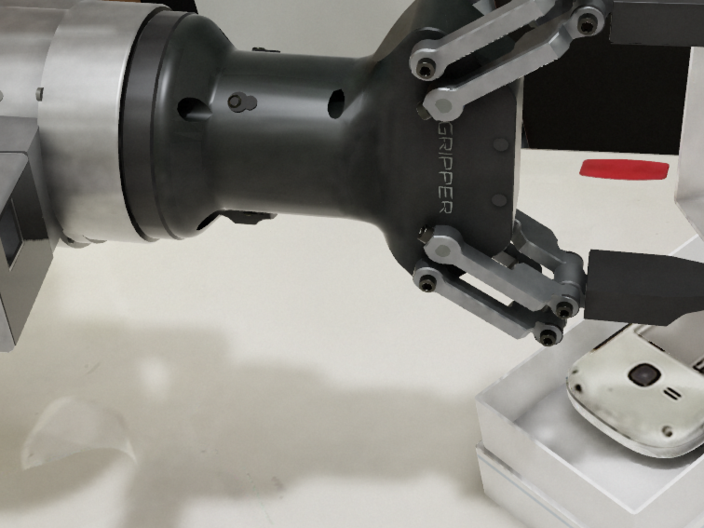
Input: Is the spot at [290, 328] nearer than 0.3 metres to the camera or not?
Output: no
Input: What's the camera depth reading for the spot at [426, 454], in m? Round it. Leave out the unit.
Output: 0.55
Input: Is the spot at [345, 95] at less than 0.6 metres from the camera?
Output: yes
Input: Pick the nearer of the spot at [2, 317] and the spot at [262, 513].
Output: spot at [2, 317]
Input: please estimate depth for the spot at [488, 408]
[m] Round it. Leave out the unit.
Output: 0.49
